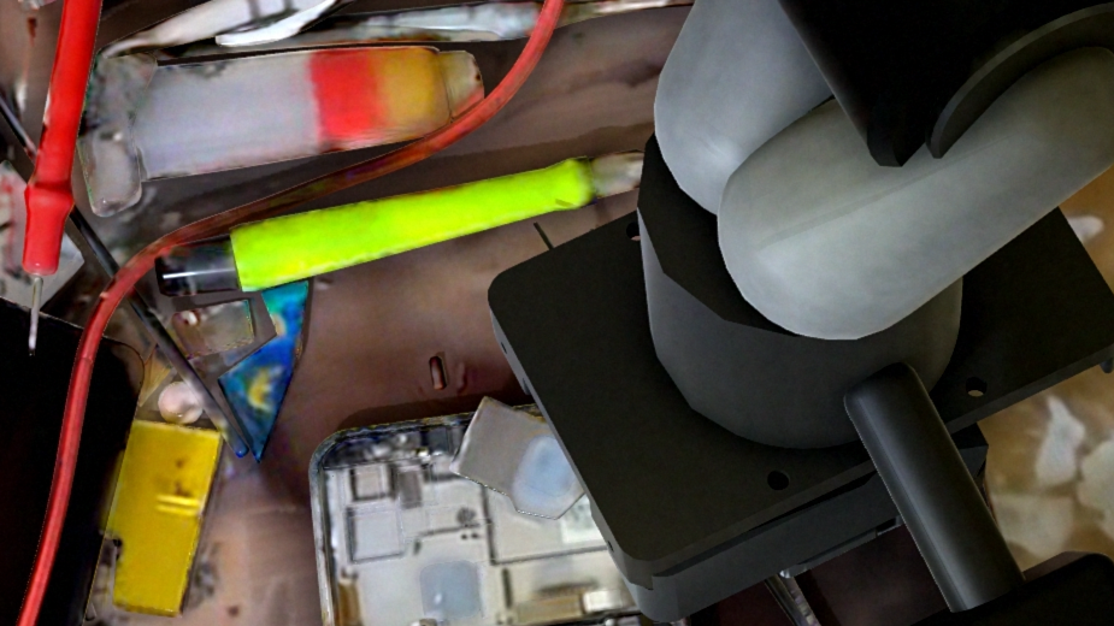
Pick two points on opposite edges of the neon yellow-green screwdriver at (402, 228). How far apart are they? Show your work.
Physical size: about 1.3 cm
Edge pixels: (396, 195), (407, 250)
Size in the image = sqrt((407 - 396)^2 + (250 - 195)^2) = 56 px
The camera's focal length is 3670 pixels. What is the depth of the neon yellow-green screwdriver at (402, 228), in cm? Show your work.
Depth = focal length * physical size / size in the image = 3670 * 1.3 / 56 = 85.2 cm
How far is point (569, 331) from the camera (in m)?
0.67
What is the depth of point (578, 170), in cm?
83.5
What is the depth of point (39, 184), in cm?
81.0
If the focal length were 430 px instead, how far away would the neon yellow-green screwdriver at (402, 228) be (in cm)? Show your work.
Depth = focal length * physical size / size in the image = 430 * 1.3 / 56 = 10.0 cm
